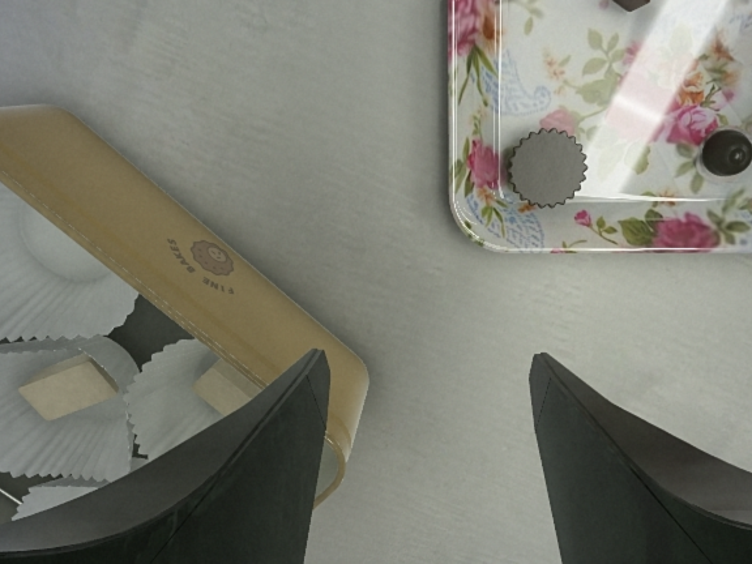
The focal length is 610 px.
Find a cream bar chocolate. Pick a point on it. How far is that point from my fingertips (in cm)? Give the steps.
Where the fingertips would meet: pixel (424, 344), depth ≈ 13.9 cm
Cream bar chocolate: pixel (81, 381), depth ≈ 24.7 cm
Ahead = object depth − fingertip depth = 24.7 − 13.9 = 10.8 cm
Right of the fingertips ≈ -14.4 cm
Down from the fingertips ≈ 2.6 cm
Total distance = √(ahead² + right² + down²) = √(10.8² + (-14.4)² + 2.6²) = 18.2 cm
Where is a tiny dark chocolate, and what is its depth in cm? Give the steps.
Position in the image: (734, 152)
Opposite edges: (727, 129), (727, 176)
Size in pixels = 176 − 129 = 47 px
True size ≈ 1.7 cm
Distance = focal length × true size / size in pixels = 610 × 1.7 / 47 = 22.1 cm
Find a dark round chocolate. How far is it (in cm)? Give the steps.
Position in the image: (548, 180)
Opposite edges: (522, 138), (572, 198)
Size in pixels = √((572 − 522)² + (198 − 138)²) = 78 px
True size ≈ 2.9 cm
Distance = focal length × true size / size in pixels = 610 × 2.9 / 78 = 22.7 cm
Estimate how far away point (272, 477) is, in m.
0.100
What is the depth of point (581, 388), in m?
0.112
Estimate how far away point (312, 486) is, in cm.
12.8
